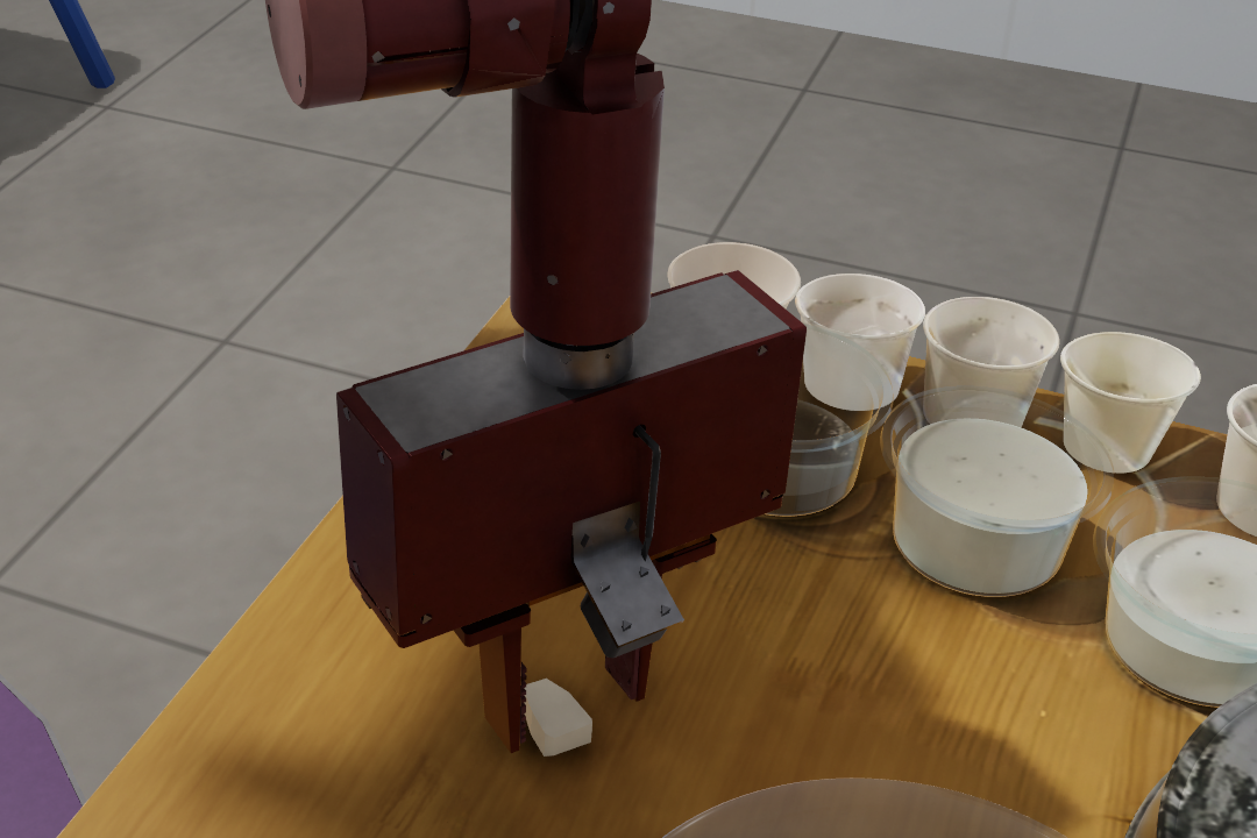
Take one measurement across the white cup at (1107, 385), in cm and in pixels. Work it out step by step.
Actual span ≈ 6.0 cm
Edges: (1060, 355), (1169, 425)
Span in pixels = √((1169 - 1060)² + (425 - 355)²) = 130 px
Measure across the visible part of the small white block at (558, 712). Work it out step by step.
Actual span ≈ 2.4 cm
Edges: (527, 724), (580, 705)
Span in pixels = √((580 - 527)² + (724 - 705)²) = 56 px
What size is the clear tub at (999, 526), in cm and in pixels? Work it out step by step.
Actual span ≈ 9.1 cm
Edges: (895, 491), (1112, 491)
Span in pixels = 1112 - 895 = 217 px
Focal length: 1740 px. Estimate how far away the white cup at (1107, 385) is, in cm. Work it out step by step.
Depth = focal length × actual span / span in pixels = 1740 × 6.0 / 130 = 80.3 cm
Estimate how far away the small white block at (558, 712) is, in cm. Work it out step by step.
Depth = focal length × actual span / span in pixels = 1740 × 2.4 / 56 = 74.6 cm
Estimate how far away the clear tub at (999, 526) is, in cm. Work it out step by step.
Depth = focal length × actual span / span in pixels = 1740 × 9.1 / 217 = 73.0 cm
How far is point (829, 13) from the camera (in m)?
2.404
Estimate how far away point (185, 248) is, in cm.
193.9
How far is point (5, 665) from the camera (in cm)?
141.9
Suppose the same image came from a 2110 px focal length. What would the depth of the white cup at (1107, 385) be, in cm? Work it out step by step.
Depth = focal length × actual span / span in pixels = 2110 × 6.0 / 130 = 97.4 cm
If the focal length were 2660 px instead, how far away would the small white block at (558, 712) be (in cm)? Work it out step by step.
Depth = focal length × actual span / span in pixels = 2660 × 2.4 / 56 = 114.0 cm
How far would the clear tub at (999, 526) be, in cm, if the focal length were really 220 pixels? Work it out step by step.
Depth = focal length × actual span / span in pixels = 220 × 9.1 / 217 = 9.2 cm
